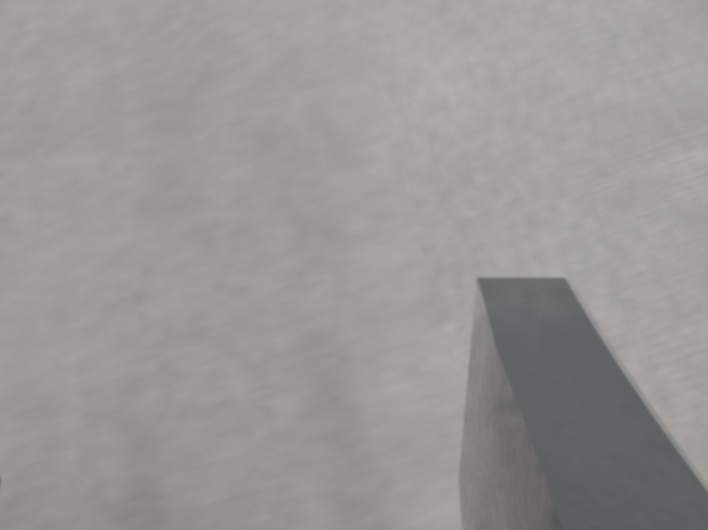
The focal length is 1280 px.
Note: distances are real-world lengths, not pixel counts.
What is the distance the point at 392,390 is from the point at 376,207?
0.05 meters

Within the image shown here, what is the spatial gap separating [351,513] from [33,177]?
0.13 meters

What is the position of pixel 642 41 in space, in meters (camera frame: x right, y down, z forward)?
(0.071, -0.055, 0.316)

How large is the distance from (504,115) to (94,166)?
0.11m

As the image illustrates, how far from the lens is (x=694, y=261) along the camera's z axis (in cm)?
29.6

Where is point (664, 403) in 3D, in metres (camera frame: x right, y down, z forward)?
(0.069, 0.031, 0.288)

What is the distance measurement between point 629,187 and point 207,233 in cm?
10.6

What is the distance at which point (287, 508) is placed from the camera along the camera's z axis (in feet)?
0.99

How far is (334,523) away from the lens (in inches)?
11.75

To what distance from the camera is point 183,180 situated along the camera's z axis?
0.34m

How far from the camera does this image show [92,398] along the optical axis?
1.060ft

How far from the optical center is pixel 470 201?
0.31m

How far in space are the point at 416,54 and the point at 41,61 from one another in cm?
10.8

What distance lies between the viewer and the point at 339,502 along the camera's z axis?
11.80 inches

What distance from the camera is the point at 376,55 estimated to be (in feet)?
1.09

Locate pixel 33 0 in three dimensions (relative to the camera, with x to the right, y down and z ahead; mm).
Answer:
(-92, -76, 365)

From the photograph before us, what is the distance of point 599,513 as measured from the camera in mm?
65
